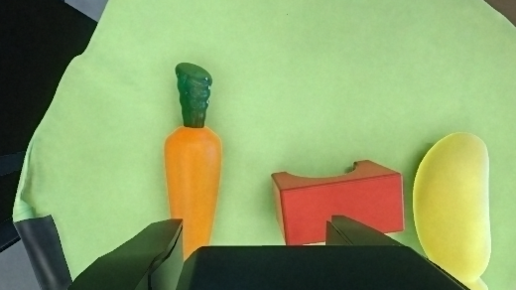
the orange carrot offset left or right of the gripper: 27 mm left
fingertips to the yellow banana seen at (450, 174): 107 mm
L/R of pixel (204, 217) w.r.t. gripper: Left
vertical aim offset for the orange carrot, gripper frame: 35 mm up
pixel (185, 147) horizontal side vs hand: Left
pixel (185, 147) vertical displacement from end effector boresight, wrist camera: 33 mm up
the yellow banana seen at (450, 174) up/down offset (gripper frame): 19 mm up
